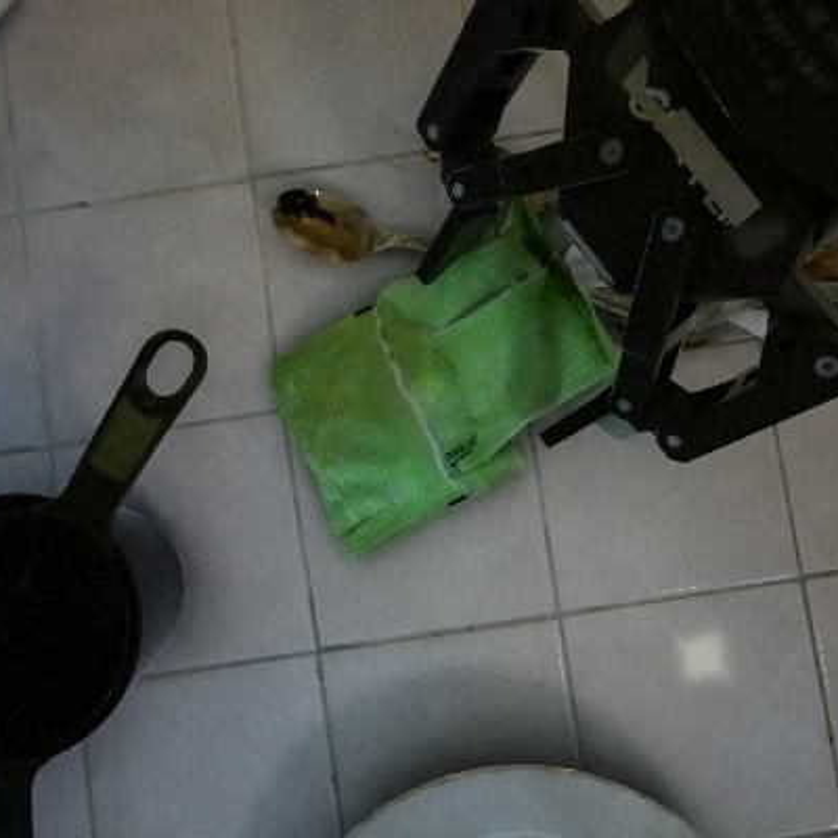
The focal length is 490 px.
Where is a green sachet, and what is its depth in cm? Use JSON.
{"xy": [495, 342], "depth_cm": 20.3}
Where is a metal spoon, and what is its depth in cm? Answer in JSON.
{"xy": [334, 227], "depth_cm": 22.8}
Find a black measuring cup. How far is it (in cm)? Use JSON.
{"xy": [45, 637], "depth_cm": 22.1}
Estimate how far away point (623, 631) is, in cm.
22.3
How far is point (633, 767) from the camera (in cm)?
22.0
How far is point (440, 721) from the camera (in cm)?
22.3
